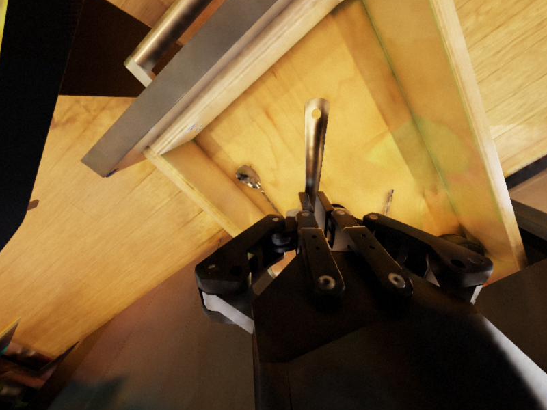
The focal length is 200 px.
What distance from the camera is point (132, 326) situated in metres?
0.907

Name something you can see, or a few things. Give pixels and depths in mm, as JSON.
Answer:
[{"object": "small mesh strainer", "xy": [312, 152], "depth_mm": 146}, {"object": "bar spoon", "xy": [254, 178], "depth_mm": 286}]

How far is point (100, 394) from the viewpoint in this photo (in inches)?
25.79

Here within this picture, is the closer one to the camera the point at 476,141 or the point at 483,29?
the point at 476,141

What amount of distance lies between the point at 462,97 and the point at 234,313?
0.239 meters

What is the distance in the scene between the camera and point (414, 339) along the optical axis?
0.036m

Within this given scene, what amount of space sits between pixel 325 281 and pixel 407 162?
11.00 inches

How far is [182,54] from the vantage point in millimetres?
133

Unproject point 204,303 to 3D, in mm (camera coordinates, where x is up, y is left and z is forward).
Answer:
(-42, 28, 89)

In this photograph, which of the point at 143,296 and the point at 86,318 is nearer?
the point at 143,296

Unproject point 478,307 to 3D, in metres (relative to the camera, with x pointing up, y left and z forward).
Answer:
(-0.114, -0.232, 0.216)

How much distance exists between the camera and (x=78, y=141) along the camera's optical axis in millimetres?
871

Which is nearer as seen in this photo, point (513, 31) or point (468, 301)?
point (468, 301)

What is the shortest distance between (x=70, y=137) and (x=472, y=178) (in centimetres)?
125.6

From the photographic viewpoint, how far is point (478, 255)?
86 mm

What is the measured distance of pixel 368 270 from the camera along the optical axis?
8.0 cm

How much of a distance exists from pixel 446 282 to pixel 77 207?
4.462ft

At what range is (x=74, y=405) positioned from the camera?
2.369 feet
